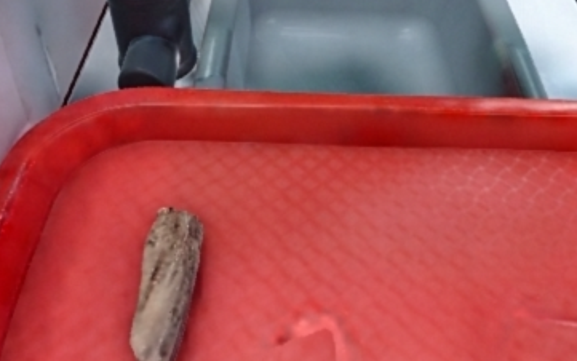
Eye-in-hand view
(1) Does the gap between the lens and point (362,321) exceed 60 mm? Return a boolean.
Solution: true
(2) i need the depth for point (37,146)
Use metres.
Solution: 0.183 m, roughly.
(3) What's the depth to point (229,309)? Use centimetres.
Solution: Close to 15.5 cm.
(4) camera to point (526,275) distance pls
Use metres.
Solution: Roughly 0.172 m from the viewpoint.
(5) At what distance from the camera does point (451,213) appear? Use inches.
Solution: It's roughly 7.5 in from the lens.
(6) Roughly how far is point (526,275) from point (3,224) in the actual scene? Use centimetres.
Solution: It comes to 19.4 cm.
